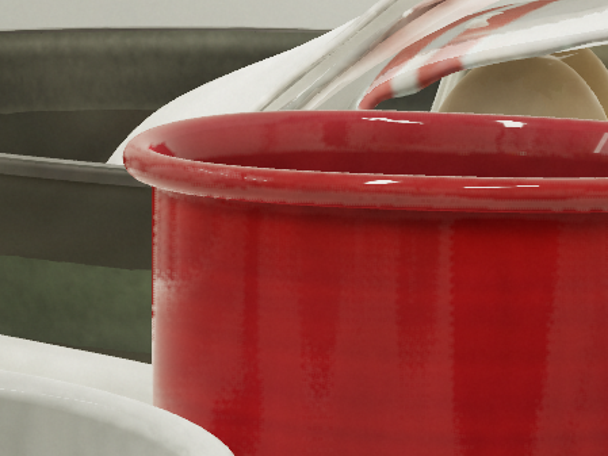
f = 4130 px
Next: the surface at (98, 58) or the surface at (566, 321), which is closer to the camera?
surface at (566, 321)

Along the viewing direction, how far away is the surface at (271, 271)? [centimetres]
55.4

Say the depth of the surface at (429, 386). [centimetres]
54.9

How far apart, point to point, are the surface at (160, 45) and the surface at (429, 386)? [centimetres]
49.0

